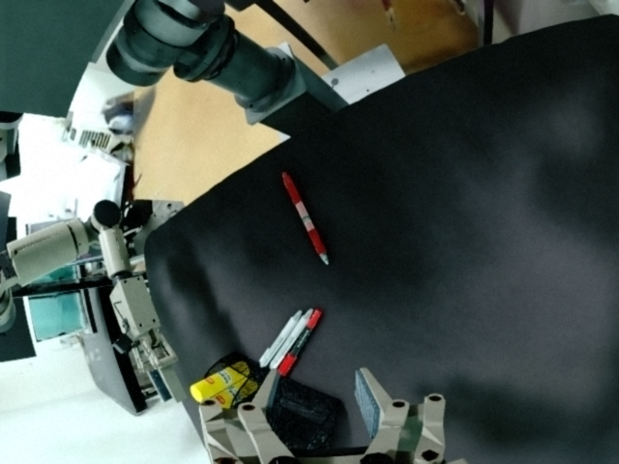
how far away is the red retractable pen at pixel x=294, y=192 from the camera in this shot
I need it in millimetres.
Approximately 373 mm.
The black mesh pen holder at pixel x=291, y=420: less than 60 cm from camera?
Yep.
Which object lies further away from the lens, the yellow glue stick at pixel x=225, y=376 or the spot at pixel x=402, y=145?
The yellow glue stick at pixel x=225, y=376, I'd say.
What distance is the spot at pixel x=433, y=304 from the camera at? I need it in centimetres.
I'd say 29.0 cm.
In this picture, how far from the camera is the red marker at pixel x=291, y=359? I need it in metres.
It's roughly 0.383 m from the lens.
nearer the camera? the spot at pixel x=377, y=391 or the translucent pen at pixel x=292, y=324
The spot at pixel x=377, y=391 is closer to the camera.
